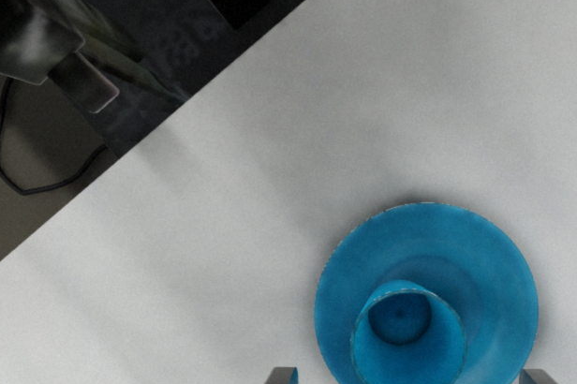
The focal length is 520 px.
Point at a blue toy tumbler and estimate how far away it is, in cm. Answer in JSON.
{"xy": [402, 340], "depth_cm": 23.3}
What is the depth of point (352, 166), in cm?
23.4
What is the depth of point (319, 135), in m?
0.232
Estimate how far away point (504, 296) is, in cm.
23.5
